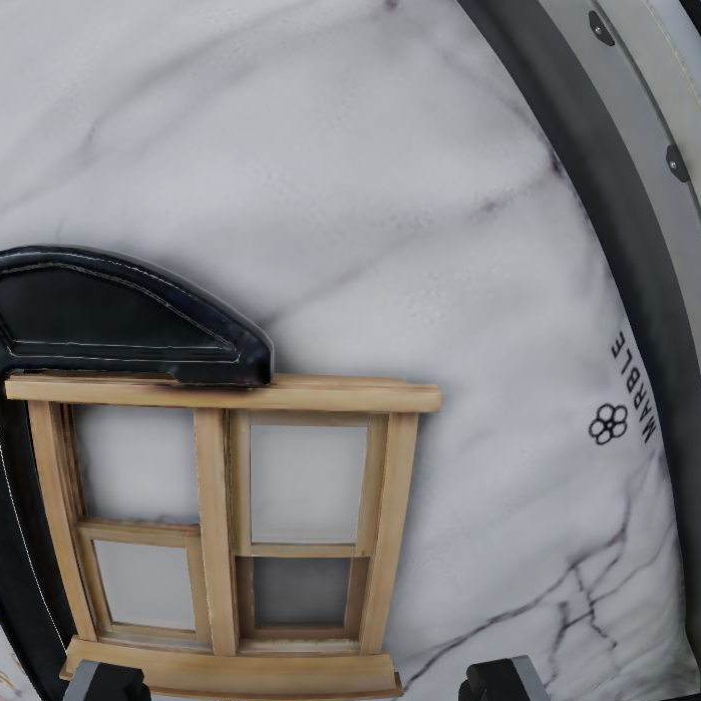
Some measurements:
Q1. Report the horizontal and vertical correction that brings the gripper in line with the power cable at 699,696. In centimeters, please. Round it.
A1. right: 25 centimetres, down: 13 centimetres

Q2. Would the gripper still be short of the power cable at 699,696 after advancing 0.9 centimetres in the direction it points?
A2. yes

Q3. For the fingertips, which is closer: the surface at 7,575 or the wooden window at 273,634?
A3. the wooden window at 273,634

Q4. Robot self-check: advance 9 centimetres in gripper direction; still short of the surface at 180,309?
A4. no

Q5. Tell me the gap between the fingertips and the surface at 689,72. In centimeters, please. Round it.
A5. about 17 centimetres

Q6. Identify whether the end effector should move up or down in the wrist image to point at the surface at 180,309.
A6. up

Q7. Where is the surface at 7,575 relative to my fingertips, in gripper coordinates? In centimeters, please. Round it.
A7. left: 13 centimetres, down: 4 centimetres, forward: 7 centimetres

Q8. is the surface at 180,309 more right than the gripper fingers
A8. no

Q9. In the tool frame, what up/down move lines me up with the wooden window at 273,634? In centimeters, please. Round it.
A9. down: 6 centimetres

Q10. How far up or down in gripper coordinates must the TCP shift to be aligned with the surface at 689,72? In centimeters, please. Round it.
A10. up: 15 centimetres

